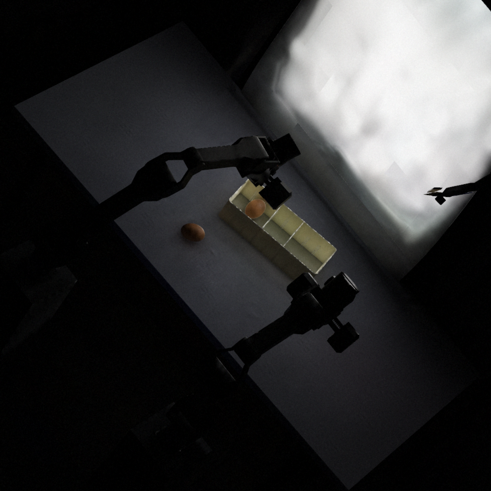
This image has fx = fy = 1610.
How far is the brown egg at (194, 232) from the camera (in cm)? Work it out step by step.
Real size ≈ 5.7 cm
Edges: (181, 232), (204, 232)
Size in pixels = 204 − 181 = 23 px
Depth = focal length × real size ÷ size in pixels = 1610 × 5.7 ÷ 23 = 399.0 cm
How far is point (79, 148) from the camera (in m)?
3.913
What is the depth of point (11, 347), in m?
3.792
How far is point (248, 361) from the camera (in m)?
3.224
